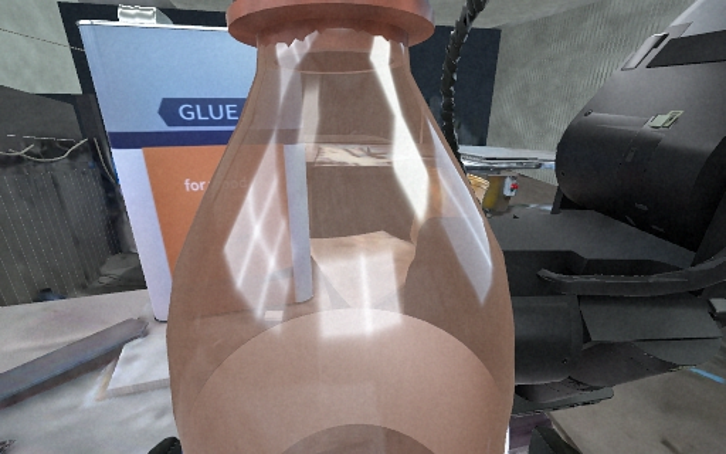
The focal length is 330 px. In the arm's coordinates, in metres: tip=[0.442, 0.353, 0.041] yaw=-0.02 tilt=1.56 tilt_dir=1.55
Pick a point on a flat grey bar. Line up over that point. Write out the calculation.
Flat grey bar: pixel (30, 378)
Going straight down, the gripper lands: below the image
Gap right in the image ≈ -0.293 m
Gap up in the image ≈ 0.175 m
Image right, in the arm's axes = (cos(yaw), sin(yaw)) = (cos(-0.02), sin(-0.02)) = (1.000, -0.020)
Image up, in the arm's axes = (-sin(yaw), cos(yaw)) = (0.020, 1.000)
Move = gap right · image right + gap up · image up = -0.293 · (1.000, -0.020) + 0.175 · (0.020, 1.000) = (-0.289, 0.181) m
Goal = tip + move = (0.442, 0.353) + (-0.289, 0.181) = (0.153, 0.534) m
Length of the move = √((-0.289)² + 0.181²) = 0.341 m
Lined up to begin with (within 0.02 m)? 0.341 ≥ 0.02, so no
